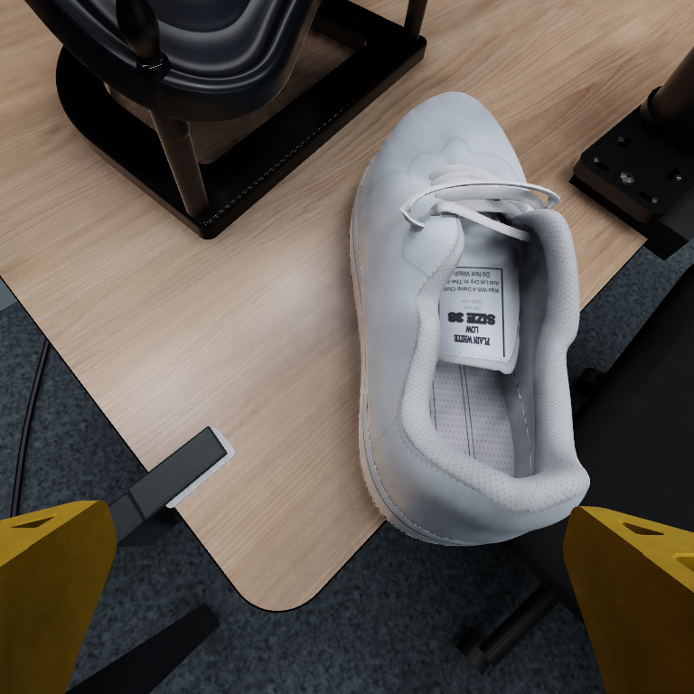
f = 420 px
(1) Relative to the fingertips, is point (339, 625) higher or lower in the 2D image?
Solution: lower
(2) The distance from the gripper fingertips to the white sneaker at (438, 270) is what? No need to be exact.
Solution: 11 cm
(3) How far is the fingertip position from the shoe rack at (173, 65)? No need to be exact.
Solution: 22 cm
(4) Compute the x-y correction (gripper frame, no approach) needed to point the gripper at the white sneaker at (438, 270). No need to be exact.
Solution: 4 cm right / 3 cm up
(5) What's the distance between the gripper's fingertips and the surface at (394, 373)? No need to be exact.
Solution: 9 cm
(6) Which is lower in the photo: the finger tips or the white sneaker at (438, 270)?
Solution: the finger tips
